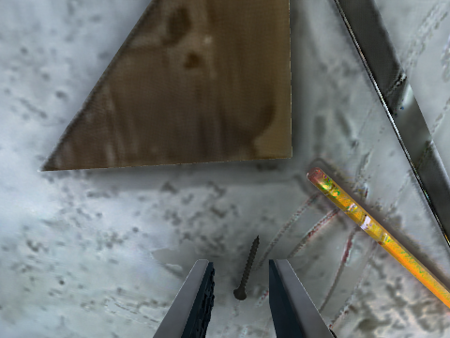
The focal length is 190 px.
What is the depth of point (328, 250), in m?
0.108
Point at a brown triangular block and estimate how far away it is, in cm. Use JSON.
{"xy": [160, 113], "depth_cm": 7.1}
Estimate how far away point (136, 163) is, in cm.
7.6
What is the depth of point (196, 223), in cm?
10.3
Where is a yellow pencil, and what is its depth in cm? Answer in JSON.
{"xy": [374, 226], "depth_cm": 9.6}
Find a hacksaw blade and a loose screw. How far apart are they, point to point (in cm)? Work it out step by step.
Hacksaw blade: pixel (430, 169), depth ≈ 9.4 cm
Loose screw: pixel (240, 295), depth ≈ 10.6 cm
Difference in the image plane ≈ 11.6 cm
Depth difference = 10.6 - 9.4 = 1.2 cm
Total distance = √(difference in the image plane² + depth difference²) = √(11.6² + 1.2²) = 11.7 cm
